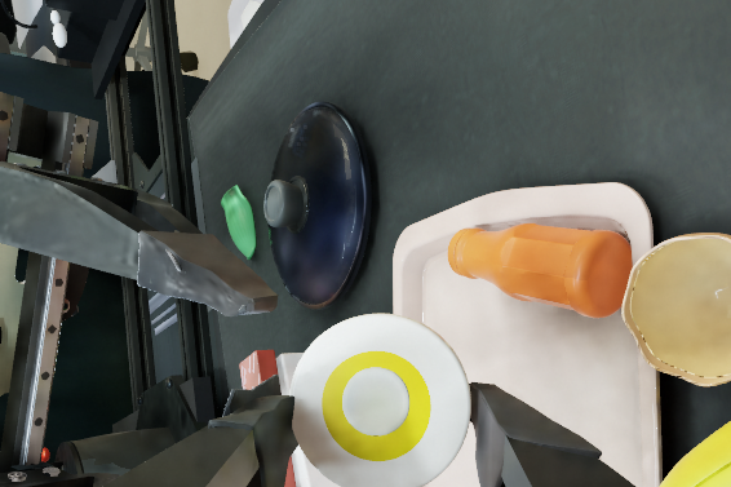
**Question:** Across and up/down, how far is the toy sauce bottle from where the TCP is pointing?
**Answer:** Right 5.8 centimetres / up 0.7 centimetres

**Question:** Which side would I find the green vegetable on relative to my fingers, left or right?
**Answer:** Left

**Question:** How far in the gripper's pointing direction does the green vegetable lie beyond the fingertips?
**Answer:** ~36.4 centimetres

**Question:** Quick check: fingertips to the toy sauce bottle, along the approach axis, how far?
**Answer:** ~7.9 centimetres

